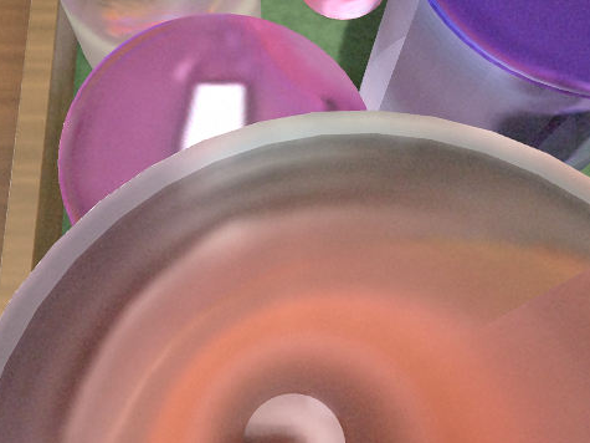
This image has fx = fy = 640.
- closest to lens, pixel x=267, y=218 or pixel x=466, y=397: pixel x=267, y=218
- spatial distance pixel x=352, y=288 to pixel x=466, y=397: 33 millimeters
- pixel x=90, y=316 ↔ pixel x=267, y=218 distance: 28 millimeters
